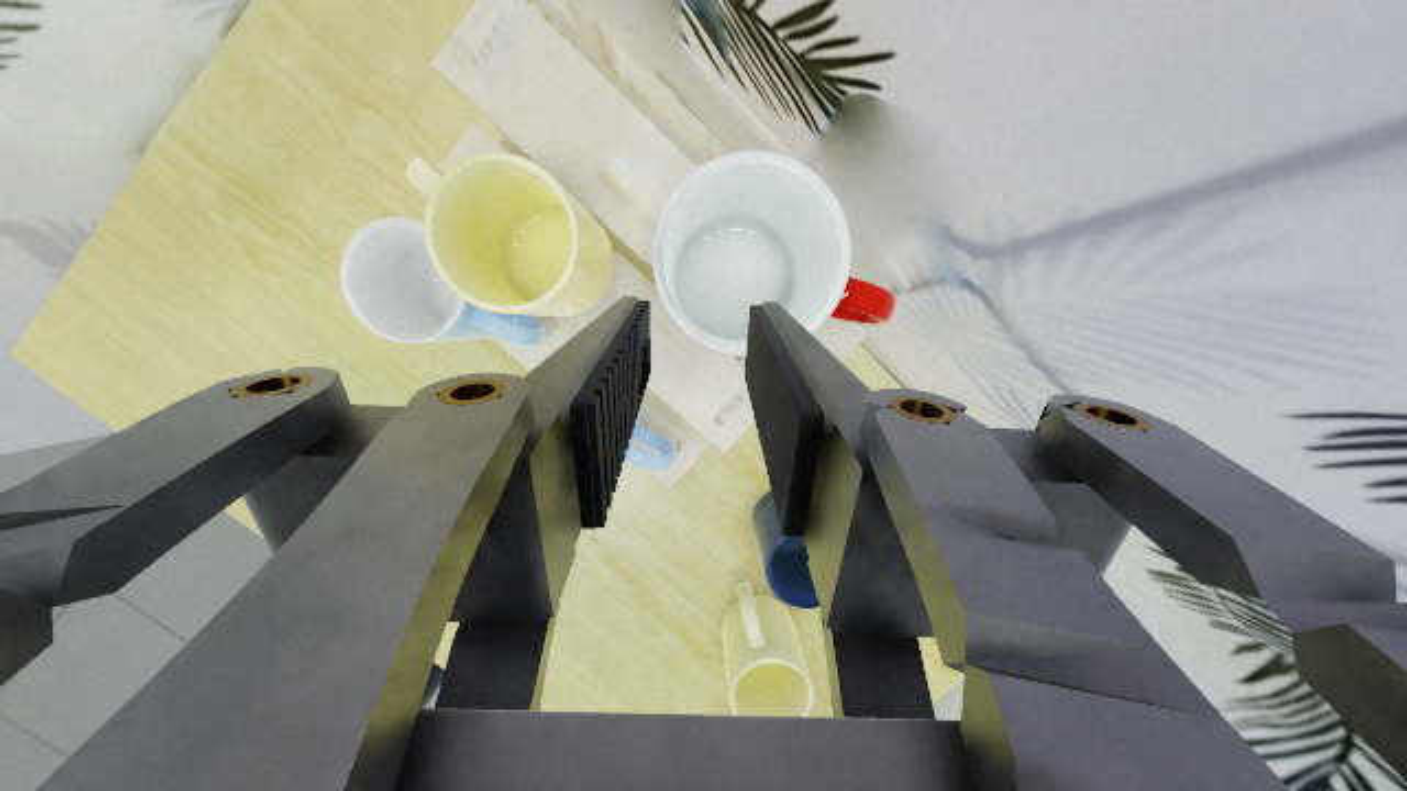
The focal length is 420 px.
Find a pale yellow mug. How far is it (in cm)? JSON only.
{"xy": [750, 620], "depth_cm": 40.3}
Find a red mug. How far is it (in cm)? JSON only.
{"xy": [777, 242], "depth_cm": 25.2}
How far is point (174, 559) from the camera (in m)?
1.242
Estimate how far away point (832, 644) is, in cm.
4.9
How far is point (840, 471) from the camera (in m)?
0.047
